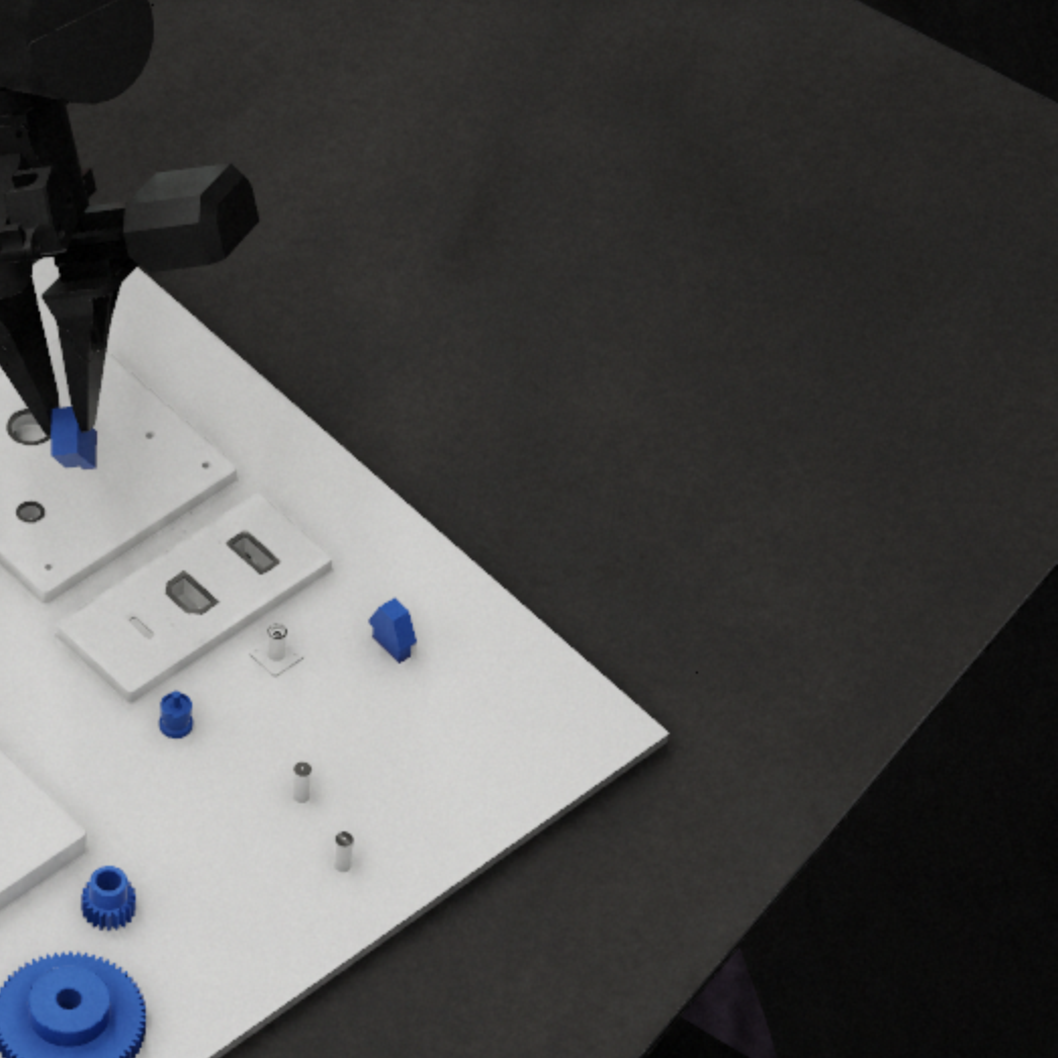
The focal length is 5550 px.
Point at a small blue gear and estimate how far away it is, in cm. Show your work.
Location: (110, 897)
Endpoints: (108, 865), (108, 932)
Apparent size = 932 - 865 = 67 px
True size ≈ 2.8 cm
Depth = focal length × true size / apparent size = 5550 × 2.8 / 67 = 231.9 cm
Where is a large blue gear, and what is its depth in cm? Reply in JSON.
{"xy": [100, 1014], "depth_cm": 225.5}
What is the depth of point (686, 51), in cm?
263.7
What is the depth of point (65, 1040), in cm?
225.4
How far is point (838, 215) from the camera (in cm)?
257.6
